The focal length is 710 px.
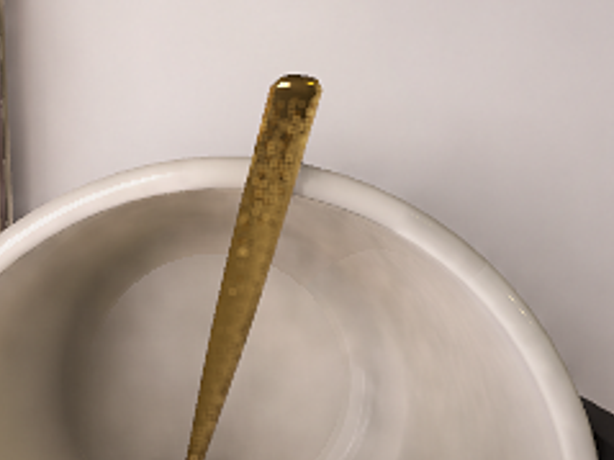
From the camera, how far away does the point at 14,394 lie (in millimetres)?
131

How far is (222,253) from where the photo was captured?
0.154 meters

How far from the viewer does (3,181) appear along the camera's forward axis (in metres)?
0.148

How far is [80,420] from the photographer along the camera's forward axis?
0.491 ft

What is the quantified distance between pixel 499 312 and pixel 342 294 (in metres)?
0.074

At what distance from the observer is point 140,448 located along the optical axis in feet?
0.498

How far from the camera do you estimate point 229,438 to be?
0.155 metres

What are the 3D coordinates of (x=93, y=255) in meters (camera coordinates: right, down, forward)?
(-0.043, 0.005, 0.140)

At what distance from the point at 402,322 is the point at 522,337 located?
0.201 ft

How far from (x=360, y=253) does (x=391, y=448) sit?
0.041 metres

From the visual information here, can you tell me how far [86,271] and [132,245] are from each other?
0.012 metres

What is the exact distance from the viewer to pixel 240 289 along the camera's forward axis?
0.290 ft

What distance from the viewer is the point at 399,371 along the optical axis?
0.150m

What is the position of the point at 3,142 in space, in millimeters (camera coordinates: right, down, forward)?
(-66, -19, 148)
